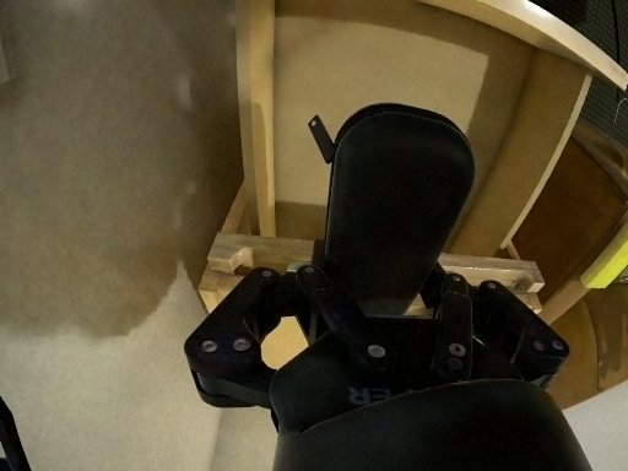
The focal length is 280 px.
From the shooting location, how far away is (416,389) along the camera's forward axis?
6.5cm

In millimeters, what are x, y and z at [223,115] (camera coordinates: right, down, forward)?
(-178, -236, 493)

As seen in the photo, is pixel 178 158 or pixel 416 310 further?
pixel 178 158

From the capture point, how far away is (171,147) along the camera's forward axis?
0.327 meters

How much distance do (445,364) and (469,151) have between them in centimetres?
7.5

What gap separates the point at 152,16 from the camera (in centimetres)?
20.6

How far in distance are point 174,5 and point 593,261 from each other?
647mm

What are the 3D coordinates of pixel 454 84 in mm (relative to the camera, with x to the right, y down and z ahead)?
(162, -174, 258)

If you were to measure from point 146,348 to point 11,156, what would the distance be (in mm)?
283

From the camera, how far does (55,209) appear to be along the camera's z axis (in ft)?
0.499

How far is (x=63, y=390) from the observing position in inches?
5.70

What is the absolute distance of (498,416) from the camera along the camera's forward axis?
30mm

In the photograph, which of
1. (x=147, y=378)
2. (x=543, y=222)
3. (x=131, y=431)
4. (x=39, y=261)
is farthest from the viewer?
(x=543, y=222)

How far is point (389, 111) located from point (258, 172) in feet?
0.661

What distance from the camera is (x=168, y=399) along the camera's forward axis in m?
0.344

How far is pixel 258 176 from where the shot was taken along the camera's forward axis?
0.275 metres

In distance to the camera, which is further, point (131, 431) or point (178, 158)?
point (178, 158)

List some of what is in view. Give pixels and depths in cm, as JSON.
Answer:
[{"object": "black glasses case", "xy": [417, 156], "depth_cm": 9.0}]
